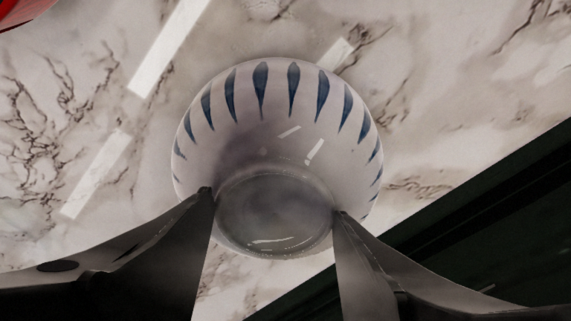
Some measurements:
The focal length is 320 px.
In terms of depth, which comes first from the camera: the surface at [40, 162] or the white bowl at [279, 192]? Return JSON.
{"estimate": "white bowl at [279, 192]"}
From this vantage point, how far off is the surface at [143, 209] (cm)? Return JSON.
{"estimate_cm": 21.5}
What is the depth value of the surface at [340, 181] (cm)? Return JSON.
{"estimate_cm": 14.2}
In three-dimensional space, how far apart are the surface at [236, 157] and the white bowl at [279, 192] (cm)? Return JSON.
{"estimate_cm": 2.4}
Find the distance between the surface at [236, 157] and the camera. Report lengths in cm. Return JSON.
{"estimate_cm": 13.6}
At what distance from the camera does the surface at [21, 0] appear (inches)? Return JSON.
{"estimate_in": 4.0}
